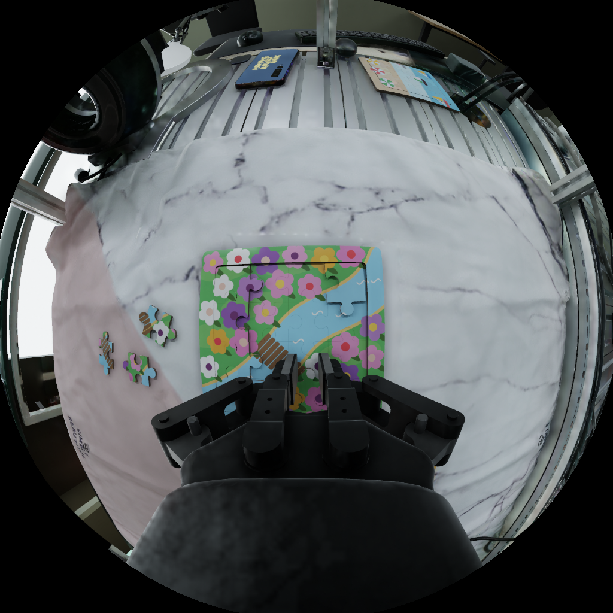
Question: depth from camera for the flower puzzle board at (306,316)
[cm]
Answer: 16.3 cm

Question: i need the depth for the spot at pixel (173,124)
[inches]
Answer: 7.2 in

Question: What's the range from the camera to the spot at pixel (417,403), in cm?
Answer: 7.9 cm

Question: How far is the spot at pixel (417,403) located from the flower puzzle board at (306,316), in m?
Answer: 0.103 m

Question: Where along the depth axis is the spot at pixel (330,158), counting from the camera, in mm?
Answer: 177 mm

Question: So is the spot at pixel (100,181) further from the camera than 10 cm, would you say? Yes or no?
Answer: yes

